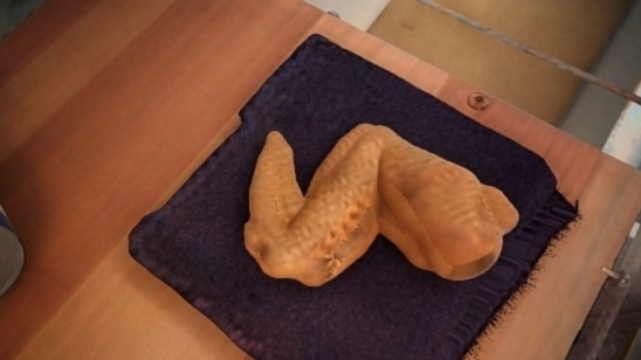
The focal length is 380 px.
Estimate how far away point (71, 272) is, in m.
0.128
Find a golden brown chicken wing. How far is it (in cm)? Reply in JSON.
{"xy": [446, 201], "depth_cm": 8.9}
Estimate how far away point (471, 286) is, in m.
0.109
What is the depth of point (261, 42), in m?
0.158
